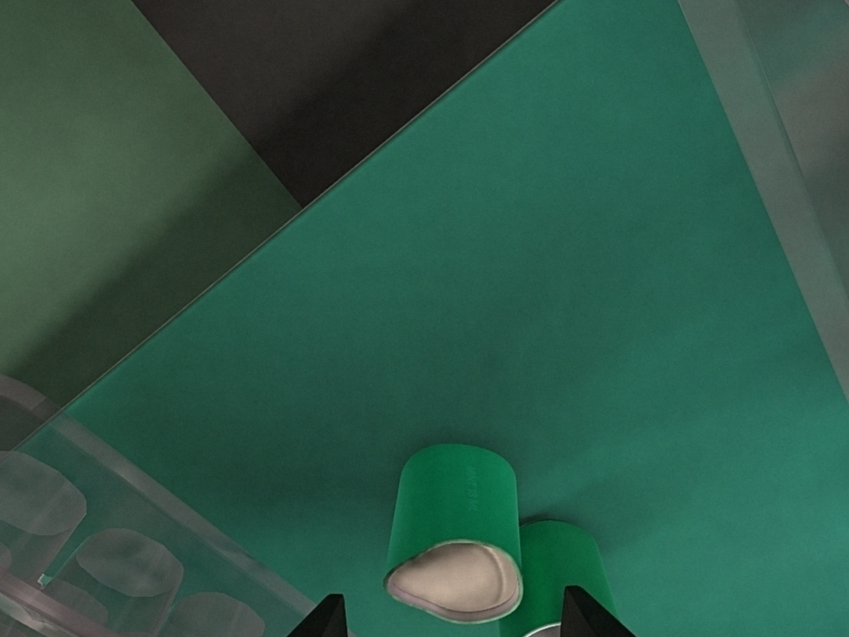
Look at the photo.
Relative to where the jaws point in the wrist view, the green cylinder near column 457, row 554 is 0.8 centimeters up.
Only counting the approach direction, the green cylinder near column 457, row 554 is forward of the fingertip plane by 0.9 centimeters.
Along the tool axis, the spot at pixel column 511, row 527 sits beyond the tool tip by 1.5 centimeters.
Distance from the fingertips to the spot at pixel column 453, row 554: 1.2 centimeters.
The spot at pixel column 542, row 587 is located 3.2 centimeters from the end effector's fingertips.
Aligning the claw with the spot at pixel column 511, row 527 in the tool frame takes 1.3 centimeters to the right and 1.1 centimeters up.
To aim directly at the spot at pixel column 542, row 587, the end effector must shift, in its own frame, down.
